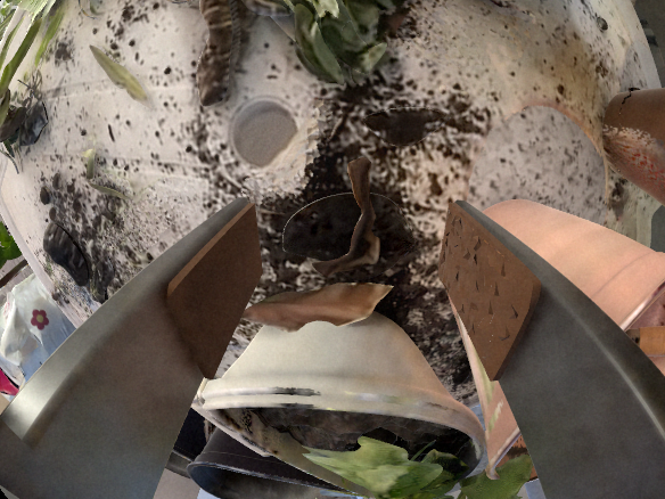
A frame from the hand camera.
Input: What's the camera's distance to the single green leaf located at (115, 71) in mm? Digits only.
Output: 136
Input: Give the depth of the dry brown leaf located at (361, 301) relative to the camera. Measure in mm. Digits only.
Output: 186
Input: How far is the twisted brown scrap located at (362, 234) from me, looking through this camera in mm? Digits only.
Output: 179
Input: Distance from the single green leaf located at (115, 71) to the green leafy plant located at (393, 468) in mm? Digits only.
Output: 281
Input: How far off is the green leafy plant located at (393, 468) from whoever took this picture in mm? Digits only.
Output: 84
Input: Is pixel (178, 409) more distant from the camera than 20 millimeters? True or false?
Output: true
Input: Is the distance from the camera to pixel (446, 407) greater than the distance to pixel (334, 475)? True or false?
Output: false
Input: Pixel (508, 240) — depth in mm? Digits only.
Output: 53
